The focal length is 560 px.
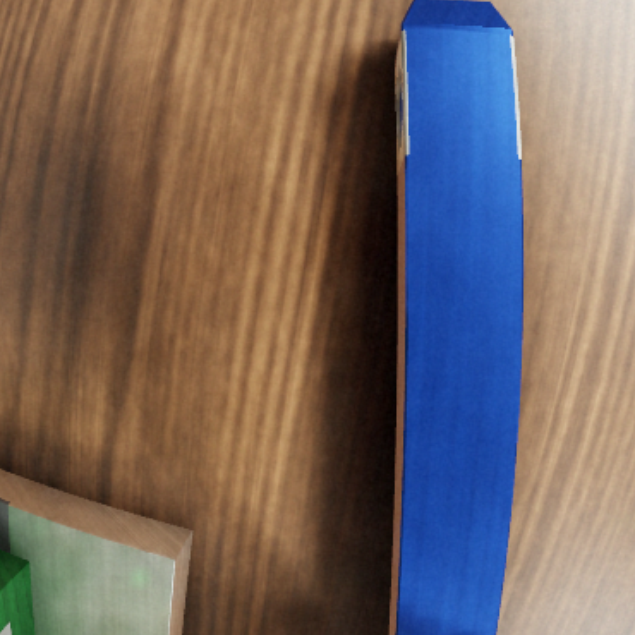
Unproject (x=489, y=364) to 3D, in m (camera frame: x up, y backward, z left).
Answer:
(-0.005, -0.063, -0.020)

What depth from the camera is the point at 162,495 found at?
8.7cm

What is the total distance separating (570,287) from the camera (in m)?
0.078

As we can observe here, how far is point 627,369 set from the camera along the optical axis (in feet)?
0.258

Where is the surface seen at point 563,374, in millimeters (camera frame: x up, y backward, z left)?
(-9, -80, -38)

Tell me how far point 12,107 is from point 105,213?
27 mm

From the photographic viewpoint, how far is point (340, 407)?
8.3cm

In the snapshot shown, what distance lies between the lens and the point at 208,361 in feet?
0.274

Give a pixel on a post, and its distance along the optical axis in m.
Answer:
(436, 258), 0.063 m

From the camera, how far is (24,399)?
8.7 centimetres

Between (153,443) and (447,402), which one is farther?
(153,443)

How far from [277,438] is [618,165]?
2.65 inches

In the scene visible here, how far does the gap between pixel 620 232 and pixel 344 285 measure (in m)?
0.043

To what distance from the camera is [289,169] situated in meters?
0.079

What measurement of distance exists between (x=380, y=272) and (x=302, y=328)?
0.014m

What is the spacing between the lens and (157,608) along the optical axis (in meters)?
0.079
